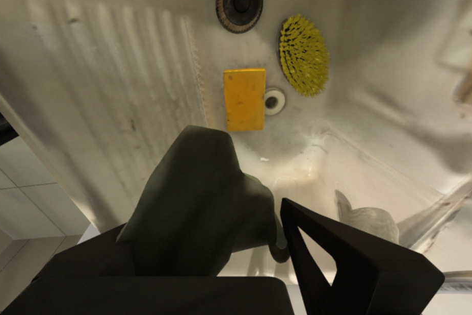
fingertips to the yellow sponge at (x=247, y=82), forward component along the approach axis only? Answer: 24.9 cm.
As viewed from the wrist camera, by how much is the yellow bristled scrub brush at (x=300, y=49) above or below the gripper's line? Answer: 11.3 cm up.
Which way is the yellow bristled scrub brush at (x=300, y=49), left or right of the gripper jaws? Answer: Right.
